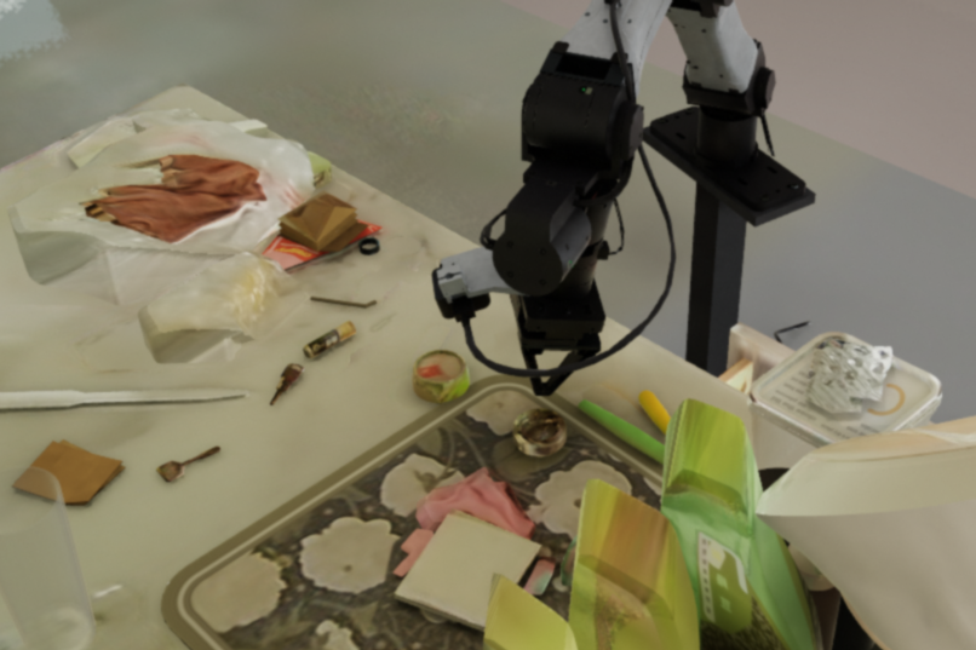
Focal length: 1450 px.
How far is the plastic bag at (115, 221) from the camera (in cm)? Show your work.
Actual size ≈ 29.5 cm
Edges: (25, 268), (277, 139)
Size in pixels = √((277 − 25)² + (268 − 139)²) = 283 px
Depth = focal length × actual size ÷ size in pixels = 1450 × 29.5 ÷ 283 = 151.1 cm
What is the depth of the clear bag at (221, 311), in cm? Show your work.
Actual size ≈ 8.2 cm
Edges: (198, 273), (241, 344)
Size in pixels = √((241 − 198)² + (344 − 273)²) = 83 px
Depth = focal length × actual size ÷ size in pixels = 1450 × 8.2 ÷ 83 = 143.3 cm
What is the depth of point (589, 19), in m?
1.108
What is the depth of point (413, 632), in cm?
110.5
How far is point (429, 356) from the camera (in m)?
1.328
